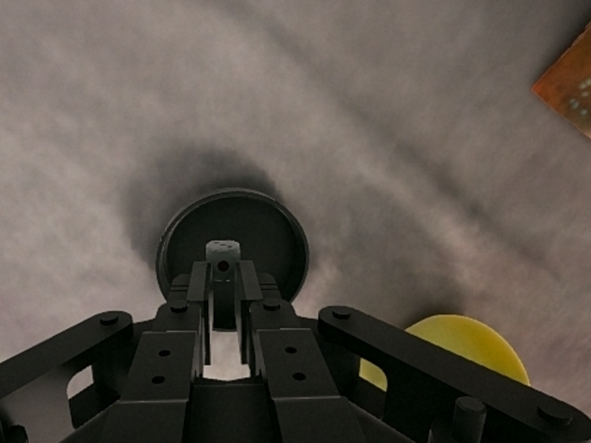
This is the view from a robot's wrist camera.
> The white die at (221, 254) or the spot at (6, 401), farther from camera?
the white die at (221, 254)
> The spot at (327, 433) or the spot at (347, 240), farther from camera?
the spot at (347, 240)
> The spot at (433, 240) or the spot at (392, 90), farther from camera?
the spot at (433, 240)
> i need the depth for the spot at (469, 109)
24.4 cm
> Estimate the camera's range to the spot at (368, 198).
24.7 cm
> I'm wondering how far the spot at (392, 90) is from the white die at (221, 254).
13.2 cm
